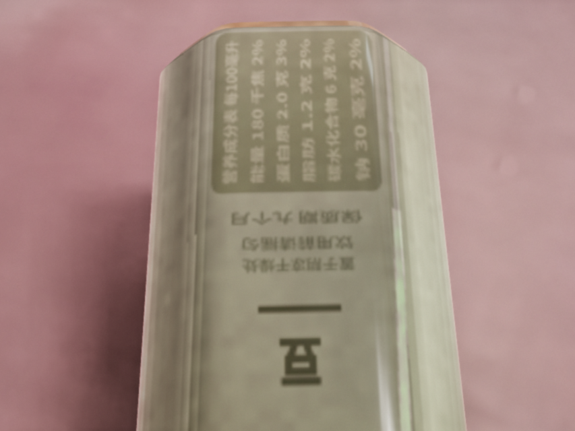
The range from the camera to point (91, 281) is 21 centimeters.
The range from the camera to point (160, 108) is 16 centimeters.
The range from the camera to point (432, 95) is 23 centimeters.
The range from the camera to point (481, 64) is 24 centimeters.
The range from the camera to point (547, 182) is 22 centimeters.
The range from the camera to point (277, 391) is 12 centimeters.
